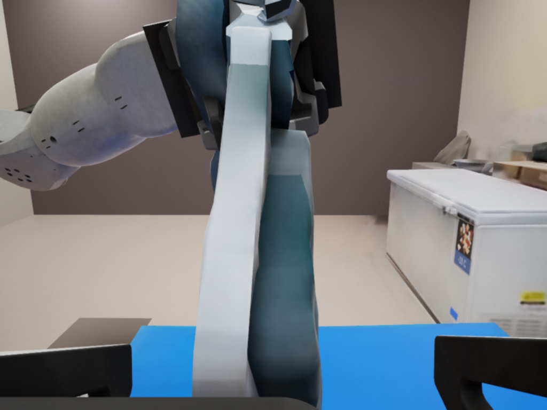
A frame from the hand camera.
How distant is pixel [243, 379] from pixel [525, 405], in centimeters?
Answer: Estimated: 52.8 centimeters.
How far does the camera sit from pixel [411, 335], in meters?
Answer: I'd say 0.596 meters.
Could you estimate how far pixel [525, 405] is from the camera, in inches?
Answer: Approximately 17.5 inches.
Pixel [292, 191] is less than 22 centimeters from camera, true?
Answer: yes
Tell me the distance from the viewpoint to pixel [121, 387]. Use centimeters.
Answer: 10.2 centimeters.
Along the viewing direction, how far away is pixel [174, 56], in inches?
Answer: Pixel [174, 56] sits about 7.3 inches away.
